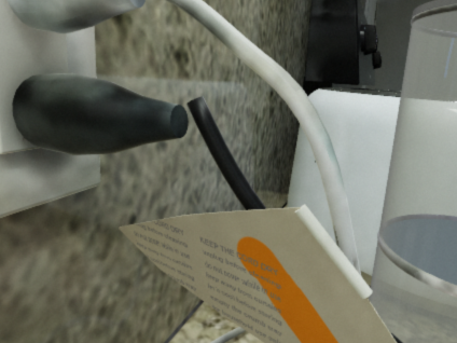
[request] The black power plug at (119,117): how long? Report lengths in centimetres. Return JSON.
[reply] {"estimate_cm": 6.2}
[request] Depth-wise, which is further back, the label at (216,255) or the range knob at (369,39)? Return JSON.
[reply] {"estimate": "range knob"}
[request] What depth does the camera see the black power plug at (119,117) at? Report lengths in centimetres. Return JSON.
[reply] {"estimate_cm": 12.5}
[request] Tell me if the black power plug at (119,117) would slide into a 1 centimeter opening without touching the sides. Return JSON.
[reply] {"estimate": false}
